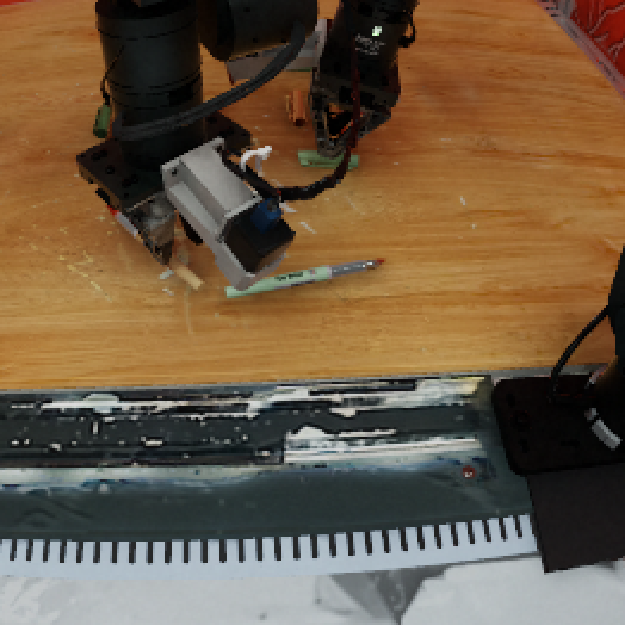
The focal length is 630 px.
From the lens, point (540, 201) is about 57 centimetres away.
Measured from the camera, the closer of point (330, 466) and point (299, 285) is point (330, 466).
Between point (599, 526) and the light green pen at (325, 275), the one that lies farther from the camera is the light green pen at (325, 275).
Point (518, 146) has a depth from the camera of 62 centimetres.
The photo places point (48, 261) at a depth of 48 centimetres.
Seen from the camera, point (339, 478) lies at a depth of 38 centimetres.
